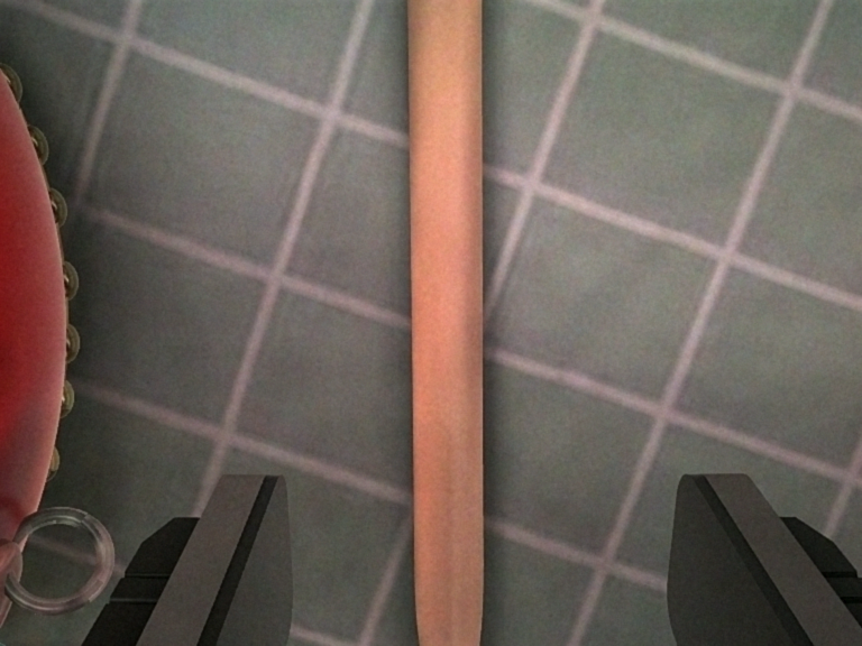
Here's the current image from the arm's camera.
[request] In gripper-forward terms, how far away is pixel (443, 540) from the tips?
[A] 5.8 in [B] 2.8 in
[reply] [B] 2.8 in
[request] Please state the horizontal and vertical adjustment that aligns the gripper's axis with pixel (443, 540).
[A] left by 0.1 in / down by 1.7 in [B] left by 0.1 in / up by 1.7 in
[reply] [A] left by 0.1 in / down by 1.7 in
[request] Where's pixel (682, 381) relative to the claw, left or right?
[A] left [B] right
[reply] [B] right
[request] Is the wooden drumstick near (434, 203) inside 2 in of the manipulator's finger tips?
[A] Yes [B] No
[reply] [B] No
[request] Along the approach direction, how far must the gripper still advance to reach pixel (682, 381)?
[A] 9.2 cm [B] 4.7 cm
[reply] [A] 9.2 cm
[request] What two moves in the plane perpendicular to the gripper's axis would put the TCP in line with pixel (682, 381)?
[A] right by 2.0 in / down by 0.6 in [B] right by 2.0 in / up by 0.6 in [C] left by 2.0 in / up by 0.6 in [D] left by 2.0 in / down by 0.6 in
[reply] [A] right by 2.0 in / down by 0.6 in
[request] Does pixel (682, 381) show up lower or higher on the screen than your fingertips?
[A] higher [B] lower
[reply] [A] higher
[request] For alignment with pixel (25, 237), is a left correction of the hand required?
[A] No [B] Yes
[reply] [B] Yes
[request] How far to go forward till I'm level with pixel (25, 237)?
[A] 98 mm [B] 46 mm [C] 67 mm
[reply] [B] 46 mm
